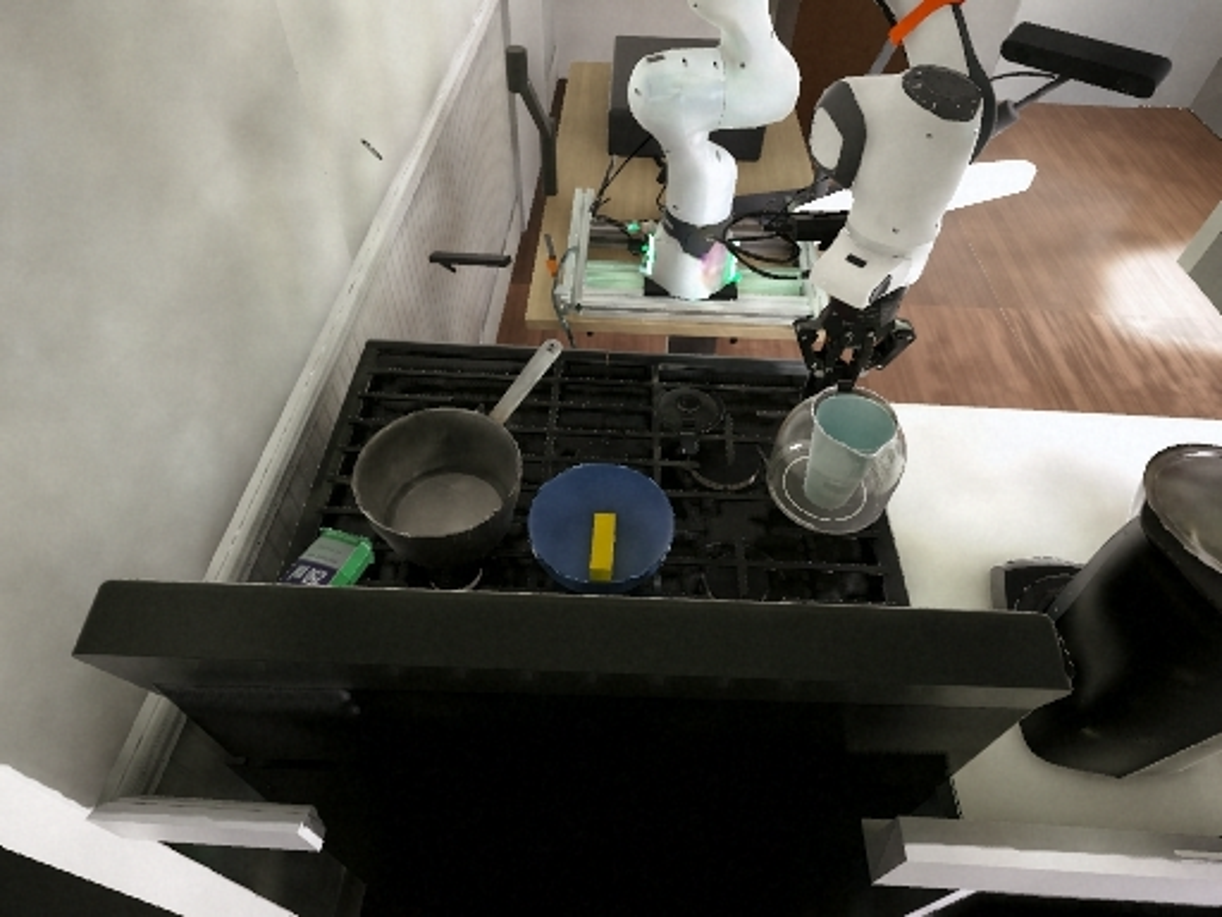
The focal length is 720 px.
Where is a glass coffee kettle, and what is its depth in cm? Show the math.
Position in the image: (822, 495)
Endpoints: (803, 525), (873, 391)
Apparent size = √((873 - 803)² + (525 - 391)²) = 151 px
Actual size ≈ 17.6 cm
Distance = focal length · actual size / apparent size = 720 · 17.6 / 151 = 83.9 cm
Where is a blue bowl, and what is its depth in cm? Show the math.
Position in the image: (559, 555)
Endpoints: (528, 528), (675, 528)
Apparent size = 675 - 528 = 147 px
Actual size ≈ 17.3 cm
Distance = focal length · actual size / apparent size = 720 · 17.3 / 147 = 84.7 cm
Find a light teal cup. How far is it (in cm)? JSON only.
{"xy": [872, 426], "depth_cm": 84.5}
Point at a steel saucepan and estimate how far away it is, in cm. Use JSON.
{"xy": [459, 469], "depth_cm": 94.8}
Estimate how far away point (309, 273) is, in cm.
107.7
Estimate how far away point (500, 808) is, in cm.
86.0
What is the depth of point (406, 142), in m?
1.50
